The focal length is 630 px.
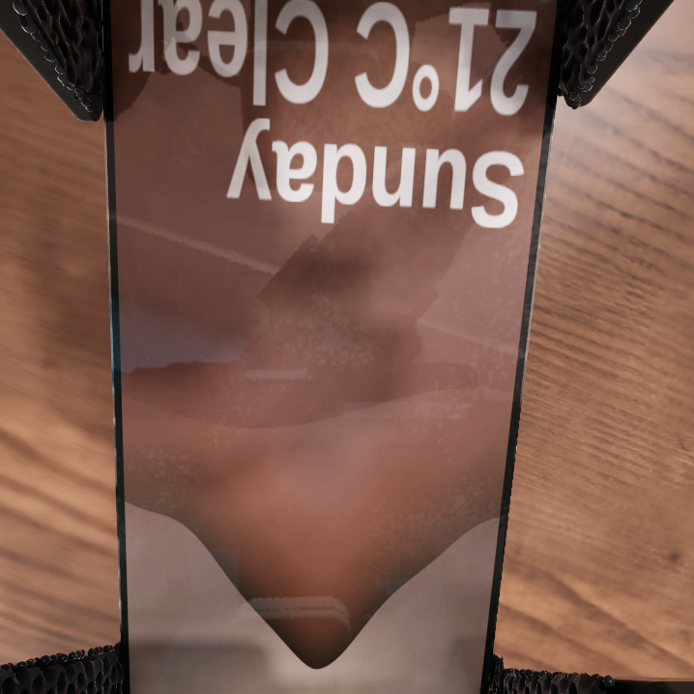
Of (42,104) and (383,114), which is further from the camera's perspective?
(42,104)

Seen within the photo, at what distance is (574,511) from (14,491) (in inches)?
8.74

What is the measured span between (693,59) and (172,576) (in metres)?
0.232

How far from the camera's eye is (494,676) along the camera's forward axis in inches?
5.29

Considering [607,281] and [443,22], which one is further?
[607,281]

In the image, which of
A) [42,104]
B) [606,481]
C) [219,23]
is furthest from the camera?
[606,481]

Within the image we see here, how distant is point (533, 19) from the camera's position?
10.5cm

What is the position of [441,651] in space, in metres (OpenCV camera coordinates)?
(0.019, 0.063, 0.130)

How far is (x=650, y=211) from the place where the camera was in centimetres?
23.0

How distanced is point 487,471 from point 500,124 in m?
0.063

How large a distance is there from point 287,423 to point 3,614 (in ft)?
0.690

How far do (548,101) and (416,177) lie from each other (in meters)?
0.025

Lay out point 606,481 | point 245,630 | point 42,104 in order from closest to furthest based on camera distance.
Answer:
point 245,630, point 42,104, point 606,481

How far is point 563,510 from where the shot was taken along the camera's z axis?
252 millimetres

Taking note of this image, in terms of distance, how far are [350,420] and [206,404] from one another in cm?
2.7

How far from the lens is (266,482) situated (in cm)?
12.2

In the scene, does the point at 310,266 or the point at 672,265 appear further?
the point at 672,265

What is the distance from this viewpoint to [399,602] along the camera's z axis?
0.417 feet

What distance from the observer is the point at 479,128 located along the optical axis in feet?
0.356

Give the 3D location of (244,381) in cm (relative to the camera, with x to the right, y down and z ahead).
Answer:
(-1.9, 0.6, 11.7)

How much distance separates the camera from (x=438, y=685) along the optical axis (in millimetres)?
131

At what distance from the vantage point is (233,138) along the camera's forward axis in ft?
0.356

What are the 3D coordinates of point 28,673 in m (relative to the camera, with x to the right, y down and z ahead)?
(-0.047, 0.048, 0.092)
